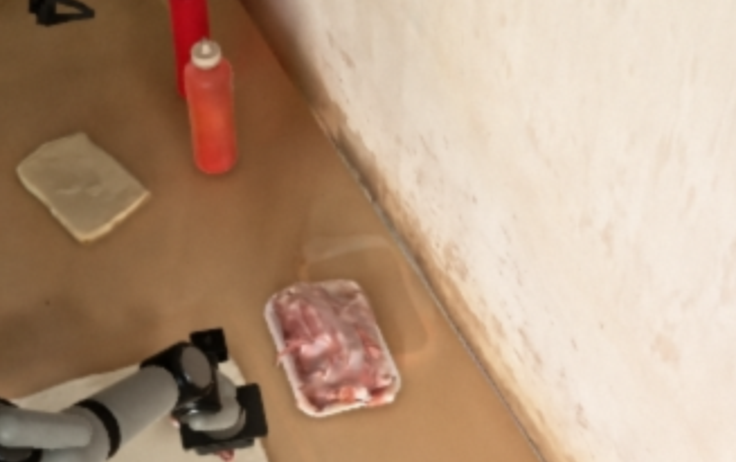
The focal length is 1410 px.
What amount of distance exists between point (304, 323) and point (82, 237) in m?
0.369

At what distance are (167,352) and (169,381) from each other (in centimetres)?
4.1

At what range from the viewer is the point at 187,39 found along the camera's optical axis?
213.2cm

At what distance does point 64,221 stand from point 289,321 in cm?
38.5

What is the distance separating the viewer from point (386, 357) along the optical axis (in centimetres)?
189.3

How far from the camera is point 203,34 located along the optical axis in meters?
2.138

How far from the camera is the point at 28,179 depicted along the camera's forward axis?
2098 millimetres

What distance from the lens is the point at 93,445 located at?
1316mm

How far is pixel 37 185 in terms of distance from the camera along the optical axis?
6.855ft

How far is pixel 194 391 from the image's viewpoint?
1479mm

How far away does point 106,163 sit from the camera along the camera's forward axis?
212.3 centimetres

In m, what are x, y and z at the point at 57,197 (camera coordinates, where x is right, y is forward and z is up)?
(-0.463, 2.076, 0.050)

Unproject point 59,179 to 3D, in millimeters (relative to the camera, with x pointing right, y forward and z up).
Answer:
(-465, 2100, 78)

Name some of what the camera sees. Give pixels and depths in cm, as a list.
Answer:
- small dough slab (64, 165): 211.8 cm
- orange-red squeeze bottle (217, 156): 210.0 cm
